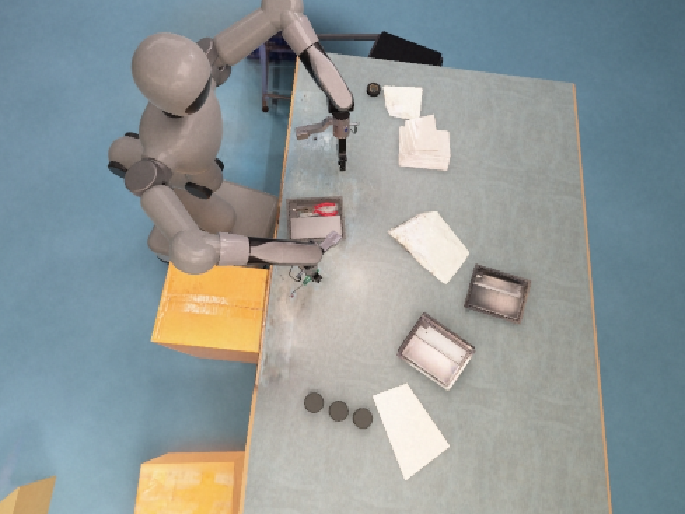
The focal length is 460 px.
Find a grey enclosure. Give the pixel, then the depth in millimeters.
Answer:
(437, 349), 1638 millimeters

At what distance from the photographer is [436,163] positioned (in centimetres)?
186.6

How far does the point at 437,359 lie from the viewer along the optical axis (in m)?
1.609

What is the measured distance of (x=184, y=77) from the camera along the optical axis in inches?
44.02

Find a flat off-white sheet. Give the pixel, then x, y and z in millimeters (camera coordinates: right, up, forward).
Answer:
(399, 98), at (244, 672, 1947)

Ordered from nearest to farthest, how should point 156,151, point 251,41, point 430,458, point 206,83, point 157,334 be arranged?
point 206,83, point 156,151, point 251,41, point 430,458, point 157,334

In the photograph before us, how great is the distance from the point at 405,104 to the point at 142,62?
1.136 meters

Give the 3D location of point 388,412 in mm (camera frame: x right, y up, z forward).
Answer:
(162, -543, 1592)

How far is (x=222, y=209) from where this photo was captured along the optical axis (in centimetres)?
216.2

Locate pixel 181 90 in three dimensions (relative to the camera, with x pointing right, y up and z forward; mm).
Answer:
(-397, 411, 1129)

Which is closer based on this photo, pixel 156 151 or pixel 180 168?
pixel 156 151

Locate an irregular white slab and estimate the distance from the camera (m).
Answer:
[450,254], 1.764 m

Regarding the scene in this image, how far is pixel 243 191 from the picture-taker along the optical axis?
2.364m

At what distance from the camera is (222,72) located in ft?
4.884

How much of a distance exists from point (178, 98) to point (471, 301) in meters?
1.199

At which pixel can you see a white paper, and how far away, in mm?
(411, 432), 1578 mm

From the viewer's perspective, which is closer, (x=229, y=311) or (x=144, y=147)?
(x=144, y=147)

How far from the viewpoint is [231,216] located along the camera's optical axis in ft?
7.258

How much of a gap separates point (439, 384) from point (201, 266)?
91.7 centimetres

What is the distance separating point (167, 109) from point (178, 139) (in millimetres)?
153

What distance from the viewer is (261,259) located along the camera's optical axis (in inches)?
50.57
